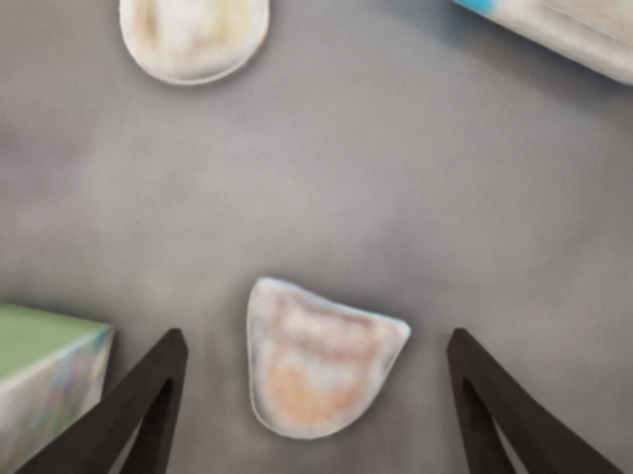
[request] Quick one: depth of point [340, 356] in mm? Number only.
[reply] 149
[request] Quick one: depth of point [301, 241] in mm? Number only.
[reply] 150
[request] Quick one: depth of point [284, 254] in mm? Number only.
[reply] 150
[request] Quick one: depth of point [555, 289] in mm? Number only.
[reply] 150
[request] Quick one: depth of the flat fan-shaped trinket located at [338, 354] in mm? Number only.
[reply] 149
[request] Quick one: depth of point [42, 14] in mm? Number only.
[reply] 144
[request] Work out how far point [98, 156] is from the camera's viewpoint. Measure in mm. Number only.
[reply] 148
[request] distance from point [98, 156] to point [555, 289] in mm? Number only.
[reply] 191
